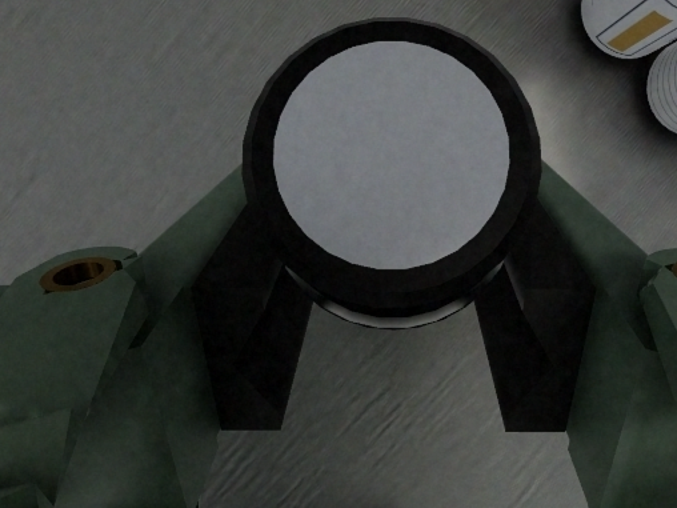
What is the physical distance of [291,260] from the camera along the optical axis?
0.045 m

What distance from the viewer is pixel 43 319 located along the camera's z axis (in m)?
0.042

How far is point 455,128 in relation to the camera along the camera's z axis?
0.044m

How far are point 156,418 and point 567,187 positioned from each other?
0.062 metres

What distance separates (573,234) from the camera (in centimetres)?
6.0

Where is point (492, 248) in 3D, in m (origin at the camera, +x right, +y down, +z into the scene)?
(0.013, -0.001, 0.042)

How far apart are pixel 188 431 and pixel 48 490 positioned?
1.01 inches

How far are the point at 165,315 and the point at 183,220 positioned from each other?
22mm

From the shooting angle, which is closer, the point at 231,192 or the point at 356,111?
the point at 356,111

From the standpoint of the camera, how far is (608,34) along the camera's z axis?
0.151 m

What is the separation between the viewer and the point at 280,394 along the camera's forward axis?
0.066 m

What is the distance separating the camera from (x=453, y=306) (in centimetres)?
6.1

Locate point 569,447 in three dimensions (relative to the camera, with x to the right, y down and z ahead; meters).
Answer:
(0.028, 0.024, 0.060)

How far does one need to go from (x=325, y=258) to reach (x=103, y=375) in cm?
1.9

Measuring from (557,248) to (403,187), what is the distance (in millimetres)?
27

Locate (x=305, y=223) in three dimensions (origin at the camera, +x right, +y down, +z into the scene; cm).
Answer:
(-0.3, -0.3, 4.4)

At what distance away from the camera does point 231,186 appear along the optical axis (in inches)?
3.14

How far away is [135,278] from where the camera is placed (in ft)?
0.161

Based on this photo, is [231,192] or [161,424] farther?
[231,192]
